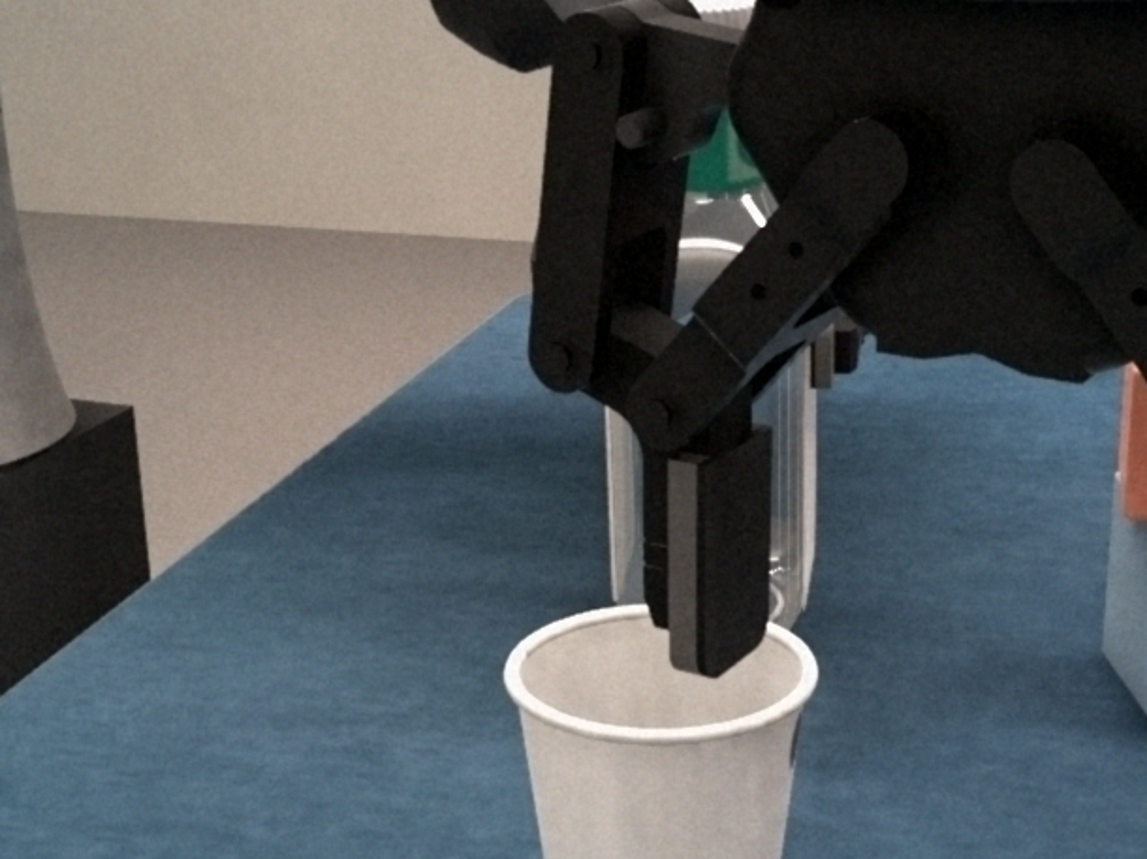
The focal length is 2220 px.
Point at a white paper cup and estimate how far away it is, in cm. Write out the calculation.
Location: (668, 854)
Opposite edges: (536, 805), (783, 838)
Apparent span = √((783 - 536)² + (838 - 805)²) = 249 px
Real span ≈ 6.1 cm
Depth = focal length · real span / apparent span = 2220 · 6.1 / 249 = 54.4 cm
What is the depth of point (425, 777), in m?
0.672
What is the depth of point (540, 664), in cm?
55.3
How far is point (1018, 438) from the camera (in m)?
0.957
